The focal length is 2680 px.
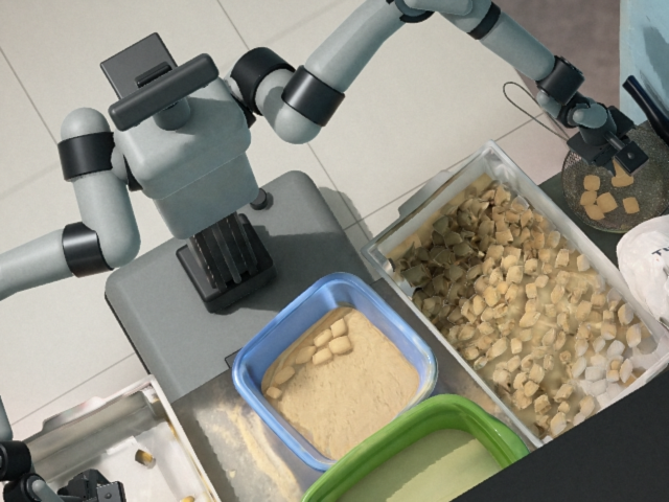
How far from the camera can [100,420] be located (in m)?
4.527

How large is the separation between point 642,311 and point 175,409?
2.653 feet

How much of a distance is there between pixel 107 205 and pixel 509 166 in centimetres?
73.8

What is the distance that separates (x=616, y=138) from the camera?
432.4cm

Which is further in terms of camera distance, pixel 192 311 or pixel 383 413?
pixel 192 311

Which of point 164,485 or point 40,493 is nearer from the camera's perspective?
point 40,493

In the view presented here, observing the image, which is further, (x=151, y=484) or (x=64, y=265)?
(x=151, y=484)

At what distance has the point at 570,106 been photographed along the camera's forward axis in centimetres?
426.5

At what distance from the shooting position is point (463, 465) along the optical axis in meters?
4.418

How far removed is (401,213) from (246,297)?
83.8 cm

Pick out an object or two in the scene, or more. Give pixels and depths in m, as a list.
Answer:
- white tray [652, 346]: 4.506 m
- blue tub [292, 316]: 4.487 m

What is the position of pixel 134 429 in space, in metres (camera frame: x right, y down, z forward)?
(-0.340, 0.303, 4.551)

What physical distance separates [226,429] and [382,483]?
29.7 centimetres

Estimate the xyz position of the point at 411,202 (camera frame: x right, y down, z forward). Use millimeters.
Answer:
(130, -82, 4535)

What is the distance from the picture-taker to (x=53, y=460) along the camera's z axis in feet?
14.922

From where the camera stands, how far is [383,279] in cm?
459.5

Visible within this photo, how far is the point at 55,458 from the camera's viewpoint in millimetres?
4549

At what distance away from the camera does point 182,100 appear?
4.137m
